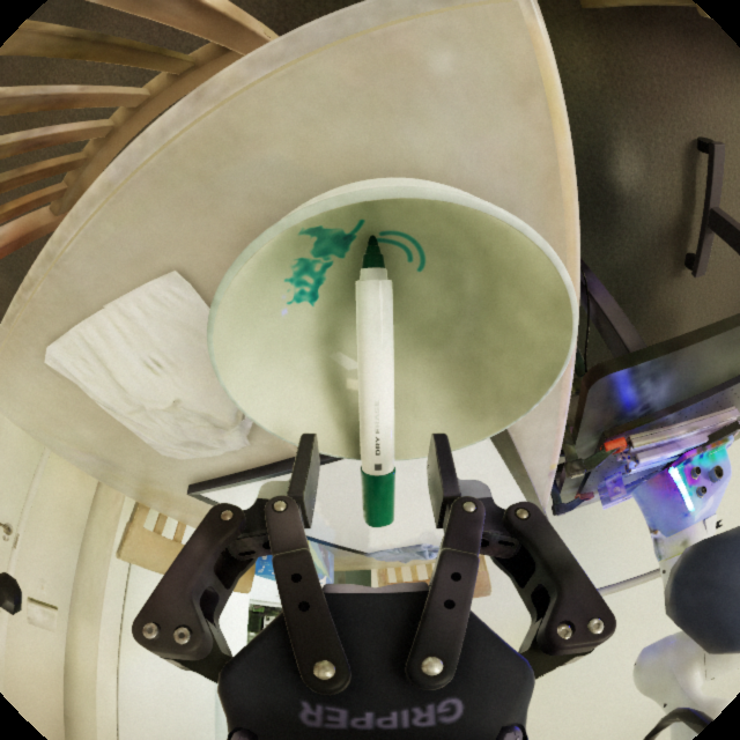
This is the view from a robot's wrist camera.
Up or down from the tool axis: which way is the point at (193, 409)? Down
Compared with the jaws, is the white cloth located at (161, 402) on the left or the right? Left
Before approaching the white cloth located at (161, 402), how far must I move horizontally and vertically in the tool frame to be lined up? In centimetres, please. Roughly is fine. Left: 18 cm and down: 4 cm
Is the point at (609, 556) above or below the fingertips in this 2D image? Below
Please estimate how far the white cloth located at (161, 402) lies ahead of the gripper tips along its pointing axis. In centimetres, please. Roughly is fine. 9 cm
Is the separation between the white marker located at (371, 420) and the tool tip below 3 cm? Yes
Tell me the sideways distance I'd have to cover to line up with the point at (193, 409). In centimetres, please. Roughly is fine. Left: 15 cm
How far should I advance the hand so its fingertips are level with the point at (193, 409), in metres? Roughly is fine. 0.10 m
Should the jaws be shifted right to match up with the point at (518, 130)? Yes
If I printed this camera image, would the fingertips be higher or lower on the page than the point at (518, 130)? Lower
